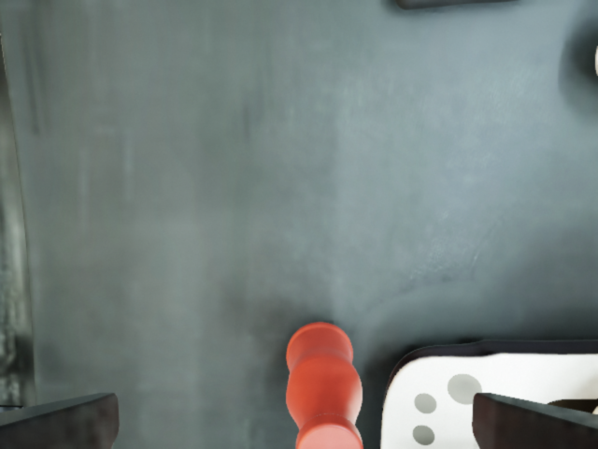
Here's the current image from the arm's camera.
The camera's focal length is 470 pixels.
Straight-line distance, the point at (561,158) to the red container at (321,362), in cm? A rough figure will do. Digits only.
13

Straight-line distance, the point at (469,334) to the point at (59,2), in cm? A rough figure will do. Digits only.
23

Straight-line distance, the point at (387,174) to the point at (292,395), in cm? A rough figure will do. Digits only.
10

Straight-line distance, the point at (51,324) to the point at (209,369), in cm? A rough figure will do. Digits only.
7

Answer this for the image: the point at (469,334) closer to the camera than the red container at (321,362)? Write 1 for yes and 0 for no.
0

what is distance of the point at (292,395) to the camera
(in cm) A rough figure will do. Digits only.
17

